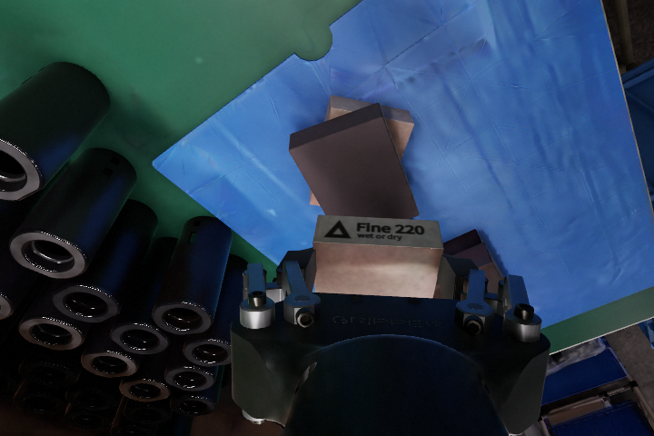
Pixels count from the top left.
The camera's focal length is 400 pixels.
For pointing straight at the sanding sponge seen at <342, 152>, is the needed shift up or down in the camera frame?
up
Tell me the end-effector-frame translation to the black hollow cylinder seen at <70, 93>.
left by 20.6 cm; up by 9.2 cm; forward by 5.3 cm
What is the fingertip distance to the black sleeve seen at <62, 234>?
21.1 cm
do i go right to grab the sanding sponge seen at <342, 152>?
nope
